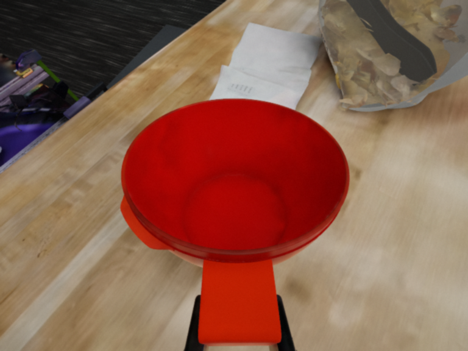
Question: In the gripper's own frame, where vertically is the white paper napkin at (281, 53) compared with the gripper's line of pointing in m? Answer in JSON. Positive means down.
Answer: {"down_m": -0.253}

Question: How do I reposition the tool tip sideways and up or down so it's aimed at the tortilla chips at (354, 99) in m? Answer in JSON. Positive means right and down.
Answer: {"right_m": 0.176, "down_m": -0.150}

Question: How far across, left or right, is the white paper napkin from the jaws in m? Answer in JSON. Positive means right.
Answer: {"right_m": 0.087}

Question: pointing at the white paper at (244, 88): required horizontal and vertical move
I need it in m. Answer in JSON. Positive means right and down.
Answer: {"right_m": 0.016, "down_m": -0.177}

